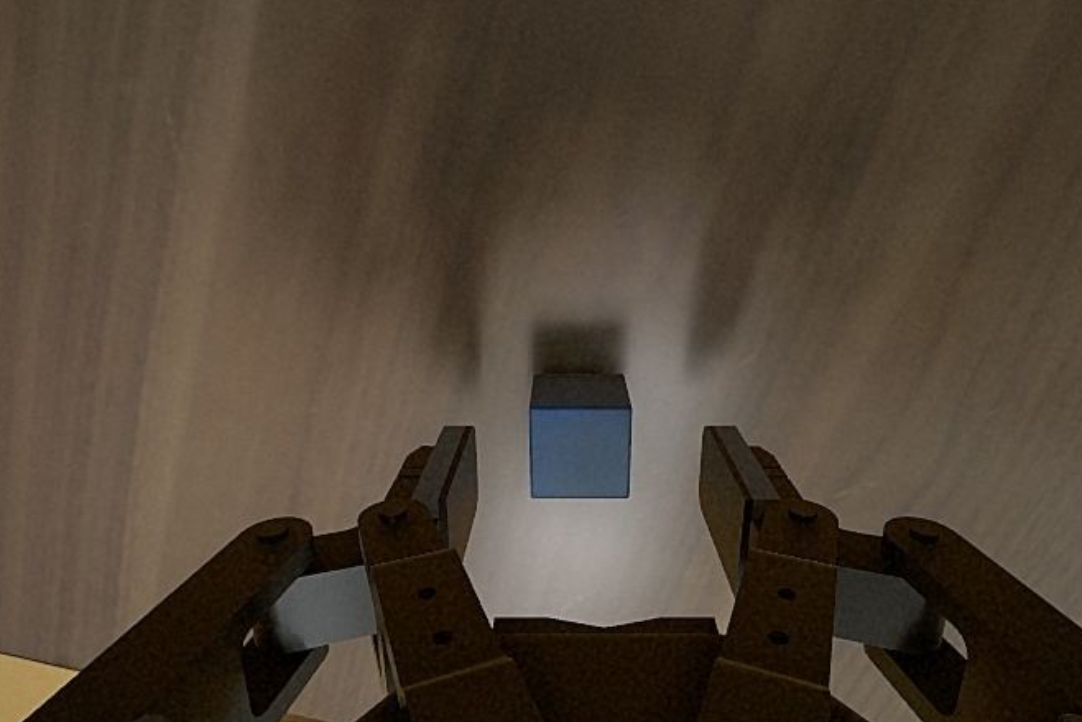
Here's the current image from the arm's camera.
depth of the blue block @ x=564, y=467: 0.17 meters
